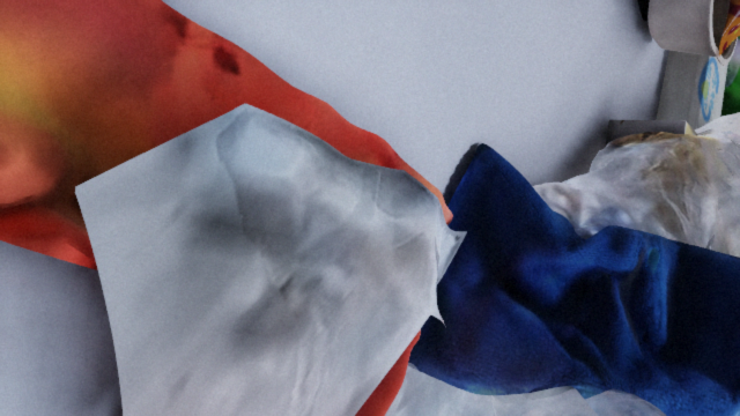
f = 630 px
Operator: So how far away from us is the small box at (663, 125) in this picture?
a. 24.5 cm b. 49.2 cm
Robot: b
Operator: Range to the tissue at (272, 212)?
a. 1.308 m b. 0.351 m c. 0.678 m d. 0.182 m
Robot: d
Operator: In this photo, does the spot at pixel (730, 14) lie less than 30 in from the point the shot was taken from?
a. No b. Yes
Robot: b
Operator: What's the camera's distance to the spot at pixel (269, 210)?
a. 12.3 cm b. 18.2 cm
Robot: b
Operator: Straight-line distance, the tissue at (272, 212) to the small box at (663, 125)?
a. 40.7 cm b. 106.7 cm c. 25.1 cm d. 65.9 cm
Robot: a
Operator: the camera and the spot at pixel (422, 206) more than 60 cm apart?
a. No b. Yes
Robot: a
